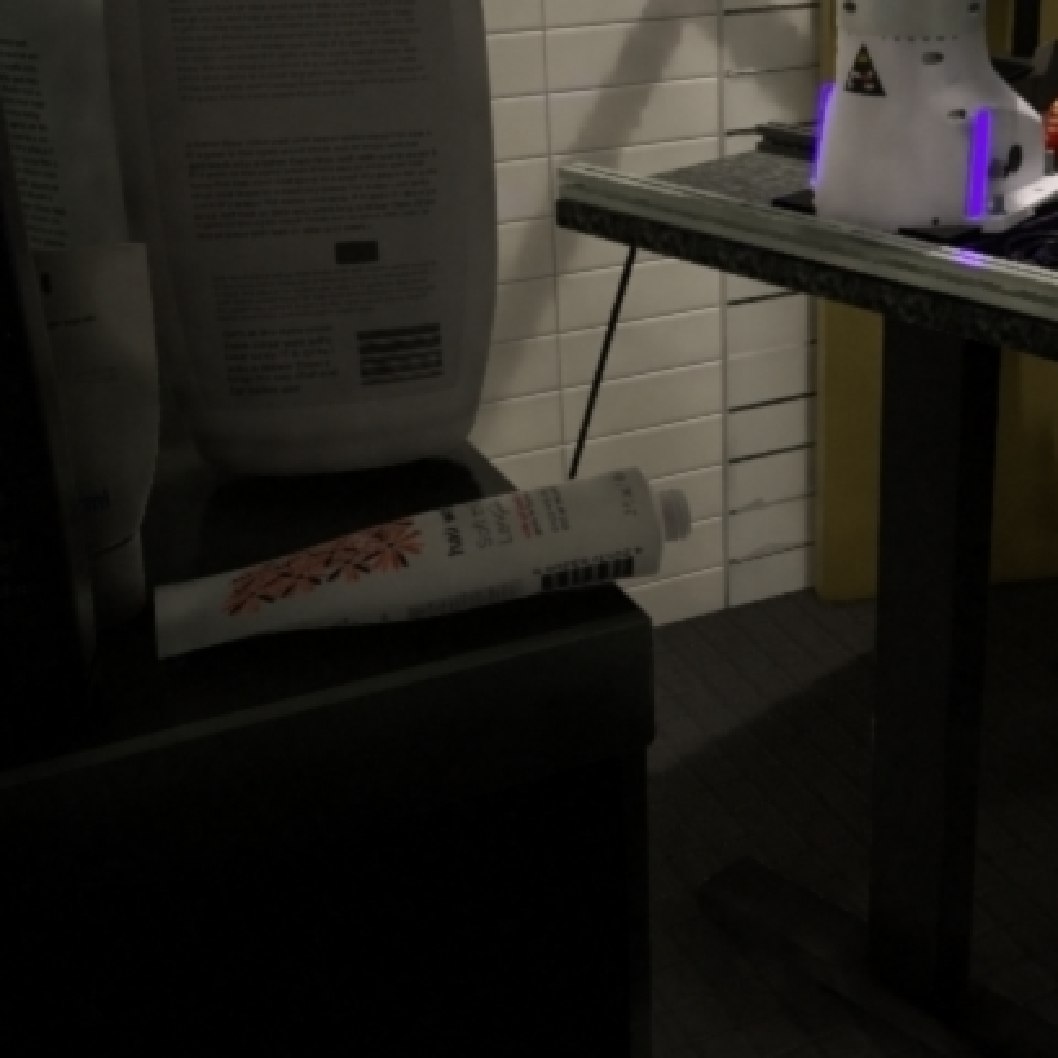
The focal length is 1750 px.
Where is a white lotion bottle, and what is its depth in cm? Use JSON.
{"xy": [270, 265], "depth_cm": 49.4}
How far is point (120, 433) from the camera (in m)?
0.436
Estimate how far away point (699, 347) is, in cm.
225.7
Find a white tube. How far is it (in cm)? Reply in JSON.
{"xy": [513, 536], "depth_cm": 43.9}
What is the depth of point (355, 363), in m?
0.508
